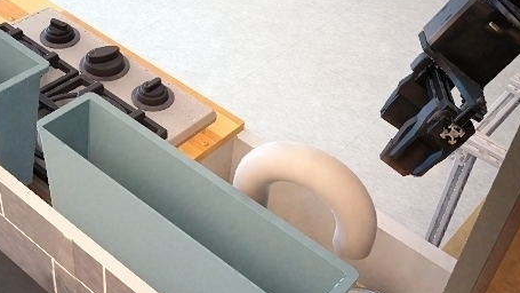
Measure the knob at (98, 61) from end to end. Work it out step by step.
Real size ≈ 4.6 cm
Edge pixels: (83, 61), (124, 61)
Size in pixels = 124 − 83 = 41 px
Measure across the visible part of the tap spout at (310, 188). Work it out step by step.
Real size ≈ 9.6 cm
Edge pixels: (250, 151), (377, 230)
Size in pixels = √((377 − 250)² + (230 − 151)²) = 150 px
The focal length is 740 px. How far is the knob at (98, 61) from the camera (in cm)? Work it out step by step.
Distance = focal length × real size / size in pixels = 740 × 4.6 / 41 = 83.0 cm
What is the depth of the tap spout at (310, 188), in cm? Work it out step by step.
Distance = focal length × real size / size in pixels = 740 × 9.6 / 150 = 47.4 cm
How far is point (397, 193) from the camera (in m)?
1.50
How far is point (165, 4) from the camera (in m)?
1.95
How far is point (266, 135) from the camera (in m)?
1.60
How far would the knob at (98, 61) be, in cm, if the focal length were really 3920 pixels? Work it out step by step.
Distance = focal length × real size / size in pixels = 3920 × 4.6 / 41 = 439.8 cm
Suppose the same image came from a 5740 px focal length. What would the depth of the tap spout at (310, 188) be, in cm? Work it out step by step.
Distance = focal length × real size / size in pixels = 5740 × 9.6 / 150 = 367.4 cm
